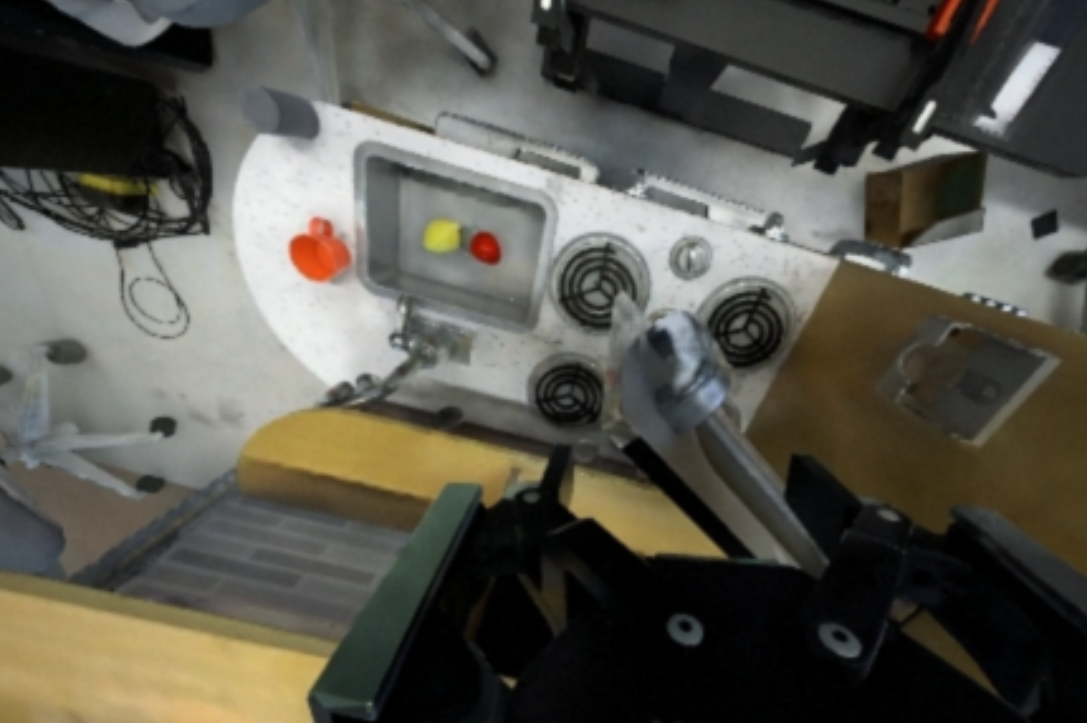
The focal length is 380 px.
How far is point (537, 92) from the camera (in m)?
0.868
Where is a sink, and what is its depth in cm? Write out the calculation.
Position in the image: (415, 185)
Edges: (353, 212), (548, 265)
Size in the image = √((548 - 353)² + (265 - 212)²) = 202 px
Physical size ≈ 25.5 cm
Depth = focal length · physical size / size in the image = 380 · 25.5 / 202 = 48.0 cm
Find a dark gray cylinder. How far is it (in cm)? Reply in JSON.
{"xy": [286, 120], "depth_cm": 40.1}
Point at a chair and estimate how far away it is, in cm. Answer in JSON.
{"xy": [8, 534], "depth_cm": 105.8}
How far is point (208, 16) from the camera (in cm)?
51.0
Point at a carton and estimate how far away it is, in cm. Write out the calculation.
Position in the image: (944, 200)
Edges: (918, 162), (936, 242)
Size in the image = √((936 - 918)² + (242 - 162)²) = 82 px
Physical size ≈ 17.1 cm
Depth = focal length · physical size / size in the image = 380 · 17.1 / 82 = 79.2 cm
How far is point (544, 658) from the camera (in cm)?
6.8
